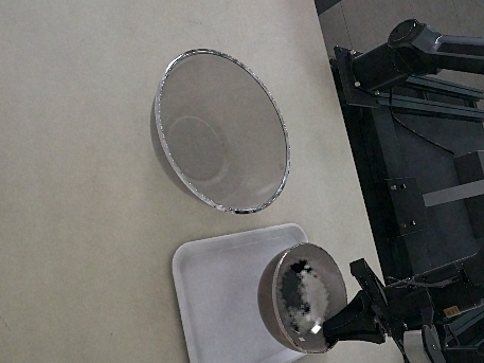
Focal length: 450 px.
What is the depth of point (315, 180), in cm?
79.9
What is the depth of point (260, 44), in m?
0.783
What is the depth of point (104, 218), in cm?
51.1
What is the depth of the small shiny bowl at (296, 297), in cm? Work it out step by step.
Real size ≈ 13.7 cm
Edge pixels: (293, 350), (311, 243)
Size in the image = √((311 − 293)² + (350 − 243)²) = 109 px
Depth = focal length × real size / size in the image = 450 × 13.7 / 109 = 56.6 cm
